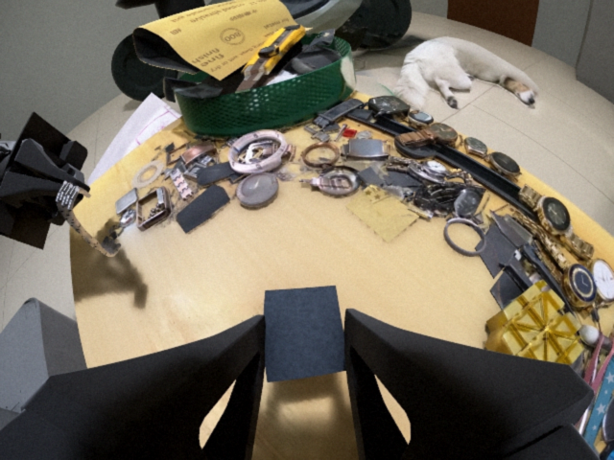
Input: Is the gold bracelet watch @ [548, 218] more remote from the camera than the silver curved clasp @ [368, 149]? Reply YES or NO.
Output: NO.
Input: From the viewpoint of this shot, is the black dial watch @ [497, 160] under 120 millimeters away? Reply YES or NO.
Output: NO.
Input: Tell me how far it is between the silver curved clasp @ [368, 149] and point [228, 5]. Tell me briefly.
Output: Roughly 330 millimeters.
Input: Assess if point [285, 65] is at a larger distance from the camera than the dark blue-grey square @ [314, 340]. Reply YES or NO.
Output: YES.
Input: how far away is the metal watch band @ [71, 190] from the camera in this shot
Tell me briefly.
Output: 106 millimeters, roughly.
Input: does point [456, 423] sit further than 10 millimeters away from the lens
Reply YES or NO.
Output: YES.
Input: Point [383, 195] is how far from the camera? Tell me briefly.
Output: About 209 millimeters from the camera.
